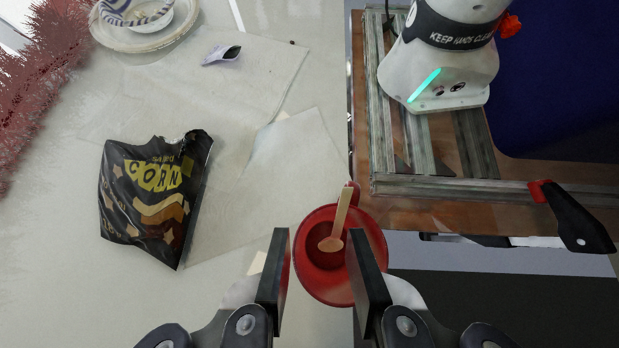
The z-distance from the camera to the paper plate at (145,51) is 0.366 m.
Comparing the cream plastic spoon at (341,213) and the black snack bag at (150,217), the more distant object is the black snack bag.
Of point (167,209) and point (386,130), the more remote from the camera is point (386,130).
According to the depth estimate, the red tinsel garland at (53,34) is 0.321 m from the camera.
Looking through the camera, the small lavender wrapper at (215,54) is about 0.366 m away.
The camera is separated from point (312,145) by 0.323 m.
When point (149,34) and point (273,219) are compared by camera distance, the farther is point (149,34).
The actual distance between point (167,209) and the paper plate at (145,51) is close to 0.339 m.
